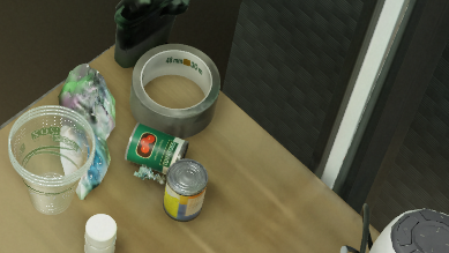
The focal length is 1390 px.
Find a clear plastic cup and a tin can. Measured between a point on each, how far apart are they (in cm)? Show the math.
Clear plastic cup: pixel (58, 149), depth ~ 158.4 cm
Tin can: pixel (185, 208), depth ~ 158.1 cm
Offset in the image plane ~ 15.9 cm
Depth offset = 158.4 - 158.1 = 0.3 cm
Distance = sqrt(offset in the image plane**2 + depth offset**2) = sqrt(15.9**2 + 0.3**2) = 15.9 cm
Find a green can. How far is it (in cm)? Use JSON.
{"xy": [148, 150], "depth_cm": 160.6}
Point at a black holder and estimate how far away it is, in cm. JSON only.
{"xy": [129, 49], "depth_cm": 166.7}
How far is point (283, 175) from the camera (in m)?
1.643
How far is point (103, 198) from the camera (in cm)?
162.2
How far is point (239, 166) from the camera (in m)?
1.646
